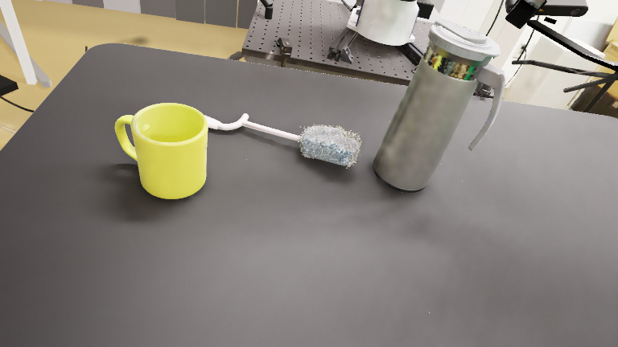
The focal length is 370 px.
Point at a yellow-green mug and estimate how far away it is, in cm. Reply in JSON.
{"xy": [183, 146], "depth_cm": 42.6}
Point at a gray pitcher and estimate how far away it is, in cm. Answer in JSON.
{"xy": [436, 94], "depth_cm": 47.5}
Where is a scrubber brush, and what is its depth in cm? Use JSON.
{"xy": [324, 143], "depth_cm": 55.4}
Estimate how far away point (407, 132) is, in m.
0.521
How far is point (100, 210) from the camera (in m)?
0.447
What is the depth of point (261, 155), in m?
0.581
